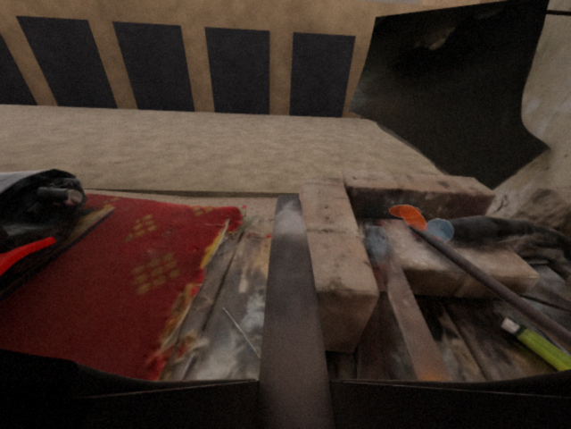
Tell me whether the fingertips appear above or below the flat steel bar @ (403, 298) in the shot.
below
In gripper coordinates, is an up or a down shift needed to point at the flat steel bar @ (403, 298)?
down
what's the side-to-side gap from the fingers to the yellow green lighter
24.8 centimeters to the right
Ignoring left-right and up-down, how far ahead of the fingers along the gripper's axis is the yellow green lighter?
approximately 14.9 centimeters
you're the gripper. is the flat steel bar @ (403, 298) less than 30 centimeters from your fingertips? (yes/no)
yes
